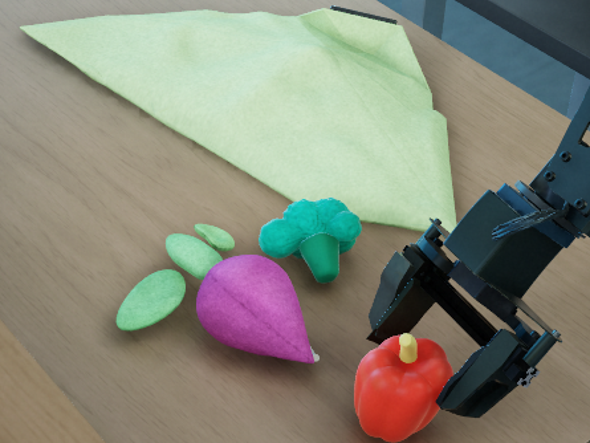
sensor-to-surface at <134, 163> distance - 85 cm
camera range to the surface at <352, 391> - 71 cm
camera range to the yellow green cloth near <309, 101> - 87 cm
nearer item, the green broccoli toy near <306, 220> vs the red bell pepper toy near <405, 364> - the red bell pepper toy
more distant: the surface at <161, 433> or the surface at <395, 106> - the surface at <395, 106>
